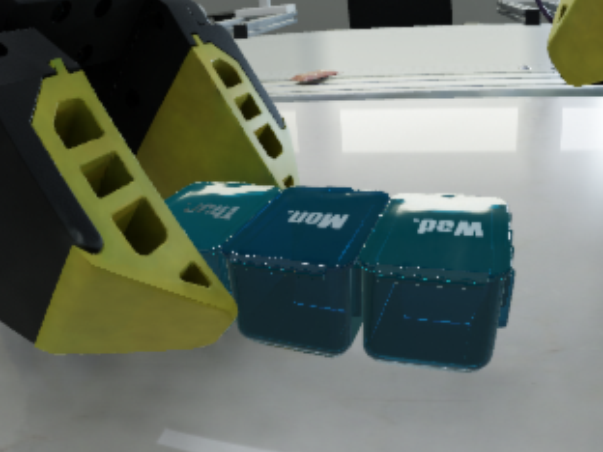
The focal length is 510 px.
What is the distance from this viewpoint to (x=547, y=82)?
0.381m

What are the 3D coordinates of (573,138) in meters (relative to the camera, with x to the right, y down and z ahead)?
(0.157, -0.045, 0.260)

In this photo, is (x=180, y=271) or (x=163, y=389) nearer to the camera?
(x=180, y=271)

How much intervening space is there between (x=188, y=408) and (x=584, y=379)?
9.5 cm

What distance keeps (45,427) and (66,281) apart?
0.171 ft

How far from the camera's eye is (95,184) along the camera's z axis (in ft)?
0.316

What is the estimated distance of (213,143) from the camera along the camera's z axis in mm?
139

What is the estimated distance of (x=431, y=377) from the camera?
0.118 m

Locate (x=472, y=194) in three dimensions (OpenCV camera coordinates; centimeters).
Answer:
(7.4, -1.2, 21.0)

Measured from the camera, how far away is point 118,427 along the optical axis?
0.109 metres

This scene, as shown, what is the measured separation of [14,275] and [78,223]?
2.3 centimetres

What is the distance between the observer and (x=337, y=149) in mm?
281

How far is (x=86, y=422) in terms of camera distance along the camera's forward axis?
110mm

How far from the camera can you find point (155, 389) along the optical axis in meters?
0.121

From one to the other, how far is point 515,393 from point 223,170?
0.097m
